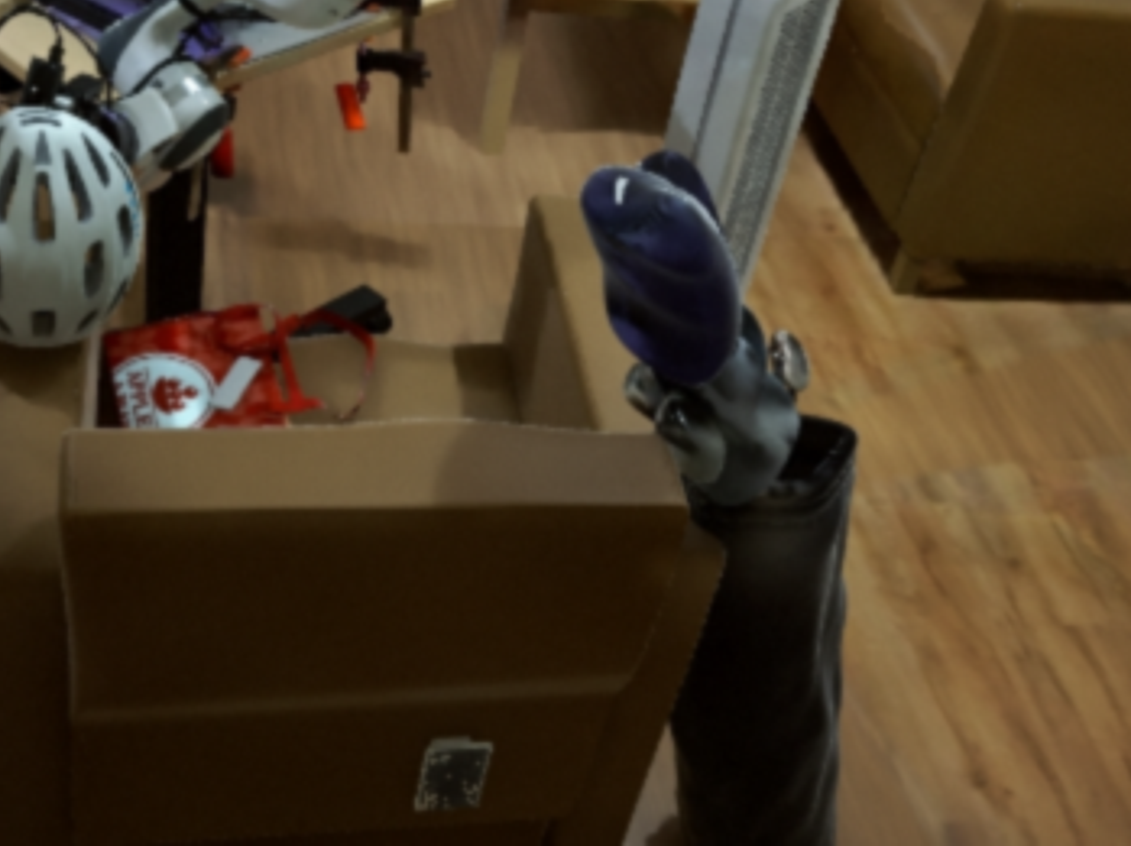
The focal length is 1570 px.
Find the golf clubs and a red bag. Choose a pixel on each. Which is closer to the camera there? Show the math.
Golf clubs: pixel (672, 238), depth ~ 136.5 cm
Red bag: pixel (170, 364), depth ~ 201.3 cm
Compare the depths: 136.5 < 201.3
Closer to the camera: golf clubs
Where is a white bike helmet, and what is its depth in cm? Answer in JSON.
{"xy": [27, 309], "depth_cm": 159.9}
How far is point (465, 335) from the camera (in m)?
2.946
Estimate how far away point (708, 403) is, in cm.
154.4
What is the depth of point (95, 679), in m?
1.491
